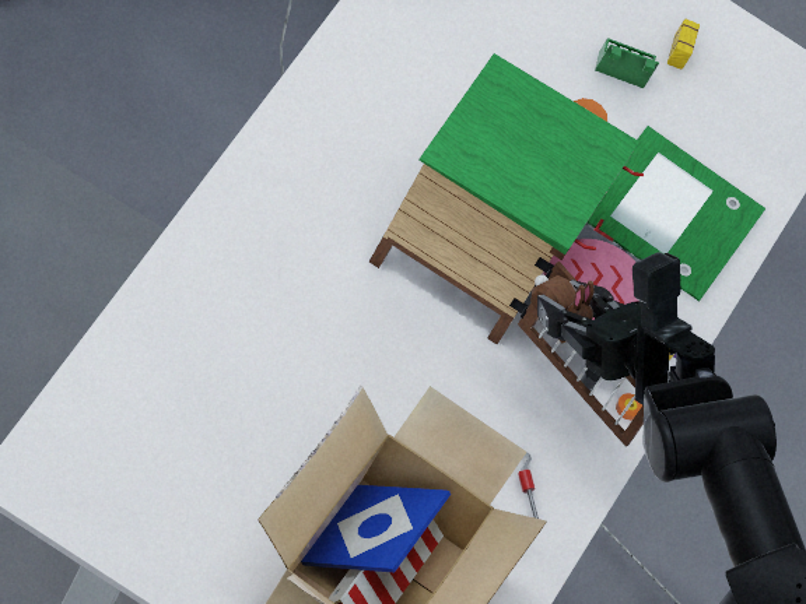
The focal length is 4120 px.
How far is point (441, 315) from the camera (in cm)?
469.8
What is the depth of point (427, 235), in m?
4.62
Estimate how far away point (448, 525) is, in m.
4.51
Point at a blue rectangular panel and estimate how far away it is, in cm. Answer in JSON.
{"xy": [378, 522], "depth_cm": 445.4}
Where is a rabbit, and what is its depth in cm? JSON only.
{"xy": [559, 288], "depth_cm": 448.2}
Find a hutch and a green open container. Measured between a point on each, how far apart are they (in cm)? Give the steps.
Hutch: at (489, 216), depth: about 455.3 cm
Green open container: at (637, 70), depth: about 495.4 cm
Difference across the image: about 25.3 cm
Depth difference = 495.4 - 455.3 = 40.1 cm
Straight-line distance = sqrt(difference across the image^2 + depth difference^2) = sqrt(25.3^2 + 40.1^2) = 47.4 cm
